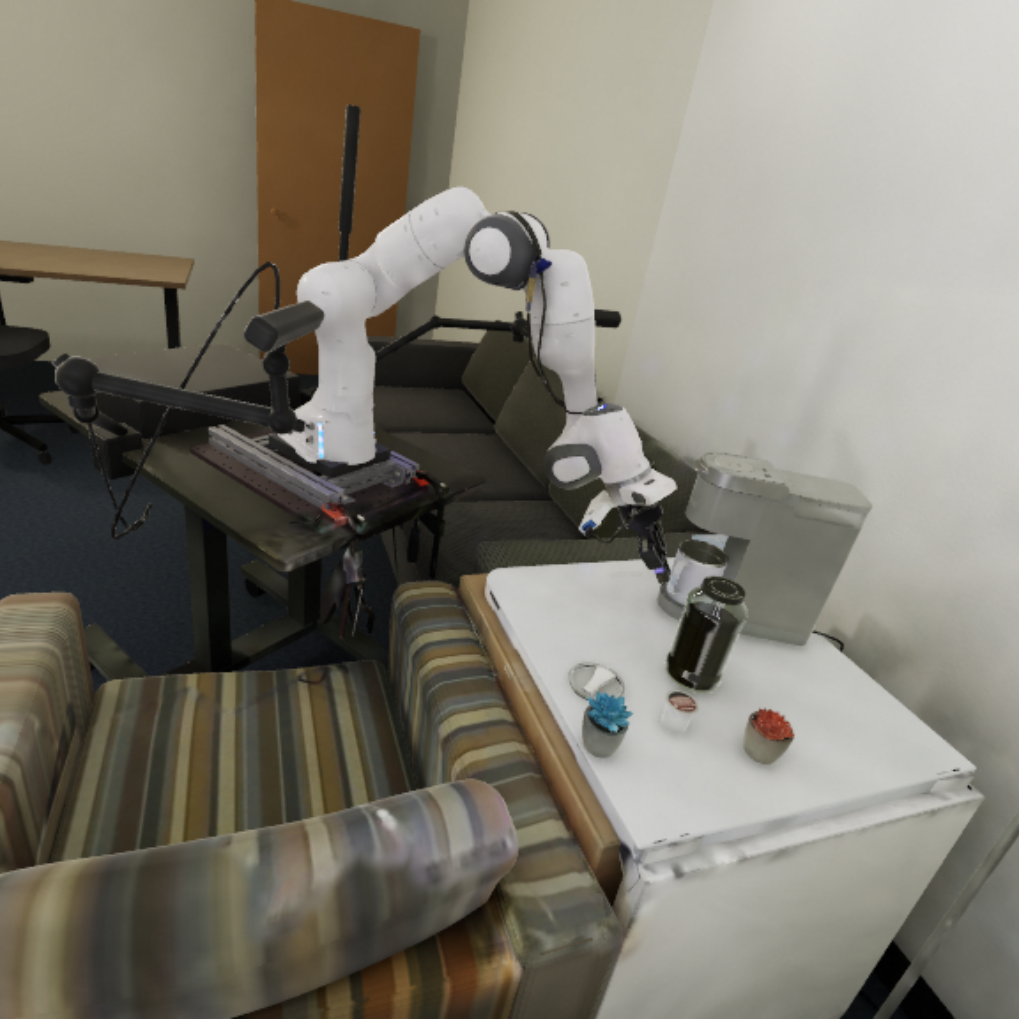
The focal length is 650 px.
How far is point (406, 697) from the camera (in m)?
1.22
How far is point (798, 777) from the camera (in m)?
0.91
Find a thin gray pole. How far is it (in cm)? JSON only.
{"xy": [931, 947], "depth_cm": 90.8}
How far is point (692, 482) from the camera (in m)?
1.66
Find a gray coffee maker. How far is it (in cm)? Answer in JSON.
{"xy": [729, 498], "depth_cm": 108.4}
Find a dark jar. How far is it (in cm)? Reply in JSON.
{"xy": [701, 660], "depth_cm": 100.9}
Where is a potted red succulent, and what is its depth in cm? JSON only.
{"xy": [768, 740], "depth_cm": 89.5}
